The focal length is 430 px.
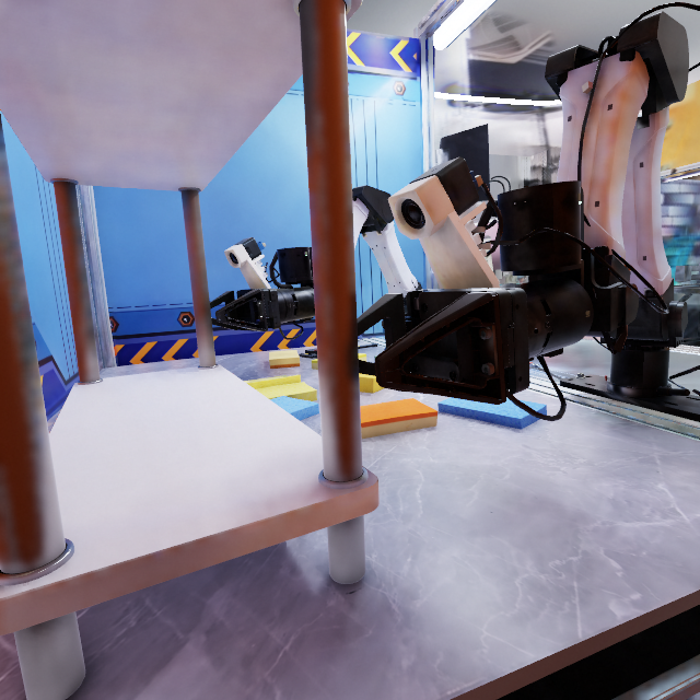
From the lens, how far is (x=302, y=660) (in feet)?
0.706

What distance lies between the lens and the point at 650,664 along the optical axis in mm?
287

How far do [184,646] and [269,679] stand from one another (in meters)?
0.053

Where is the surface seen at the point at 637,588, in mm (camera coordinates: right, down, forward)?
(169, 141, 254)

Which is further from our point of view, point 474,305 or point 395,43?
point 395,43

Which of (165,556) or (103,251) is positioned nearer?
(165,556)

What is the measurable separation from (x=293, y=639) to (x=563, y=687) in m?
0.183

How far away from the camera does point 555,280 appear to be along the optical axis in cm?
33.7

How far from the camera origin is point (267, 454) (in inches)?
12.20

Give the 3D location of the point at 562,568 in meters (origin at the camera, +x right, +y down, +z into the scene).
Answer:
(0.136, 0.139, 0.274)

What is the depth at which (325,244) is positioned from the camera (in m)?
0.235

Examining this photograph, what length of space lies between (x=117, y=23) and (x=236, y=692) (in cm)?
35.1

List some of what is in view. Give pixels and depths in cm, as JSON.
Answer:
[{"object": "light yellow cleaning sponge", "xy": [292, 356], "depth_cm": 99.7}, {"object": "orange cleaning sponge", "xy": [415, 418], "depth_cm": 53.0}]

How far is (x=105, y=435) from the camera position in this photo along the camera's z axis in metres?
0.367

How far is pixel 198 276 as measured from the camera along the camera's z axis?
638 millimetres

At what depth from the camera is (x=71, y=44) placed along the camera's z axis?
0.256m

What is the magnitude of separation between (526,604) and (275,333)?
1.145 m

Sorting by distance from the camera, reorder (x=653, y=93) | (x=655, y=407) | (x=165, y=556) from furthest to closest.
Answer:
(x=655, y=407) > (x=653, y=93) > (x=165, y=556)
